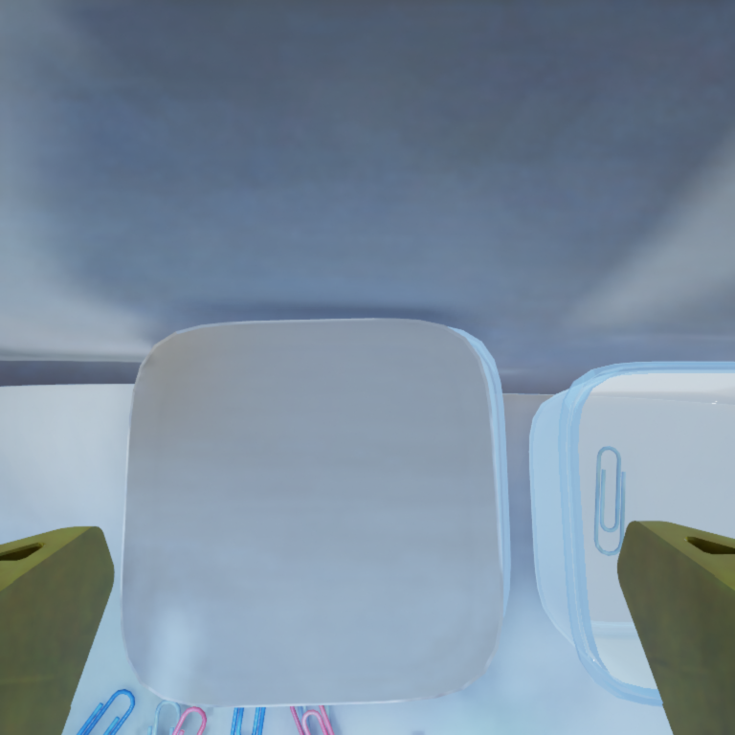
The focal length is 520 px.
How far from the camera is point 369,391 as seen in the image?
0.377 ft

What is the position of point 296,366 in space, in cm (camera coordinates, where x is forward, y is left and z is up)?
(11.6, 1.6, 0.0)

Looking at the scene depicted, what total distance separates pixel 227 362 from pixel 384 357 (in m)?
0.035

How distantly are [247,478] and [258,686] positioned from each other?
4.1 centimetres

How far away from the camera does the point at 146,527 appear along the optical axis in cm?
10.9

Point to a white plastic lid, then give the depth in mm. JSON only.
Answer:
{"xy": [386, 557], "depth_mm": 109}

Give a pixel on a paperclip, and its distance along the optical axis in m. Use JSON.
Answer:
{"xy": [617, 454], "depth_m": 0.154}

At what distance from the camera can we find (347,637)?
0.350 ft

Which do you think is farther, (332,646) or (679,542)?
(332,646)

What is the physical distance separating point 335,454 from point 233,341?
0.034 m

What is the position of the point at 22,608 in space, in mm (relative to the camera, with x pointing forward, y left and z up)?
(74, 49, -34)

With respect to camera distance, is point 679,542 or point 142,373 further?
point 142,373

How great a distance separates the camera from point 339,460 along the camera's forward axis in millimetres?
112

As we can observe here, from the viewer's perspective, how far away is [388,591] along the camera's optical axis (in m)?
0.108

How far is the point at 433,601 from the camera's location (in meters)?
0.108

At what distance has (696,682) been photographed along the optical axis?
7.6 cm

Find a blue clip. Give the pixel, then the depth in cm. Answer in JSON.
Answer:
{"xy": [131, 701], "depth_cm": 14.4}

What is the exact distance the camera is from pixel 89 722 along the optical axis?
0.471 feet
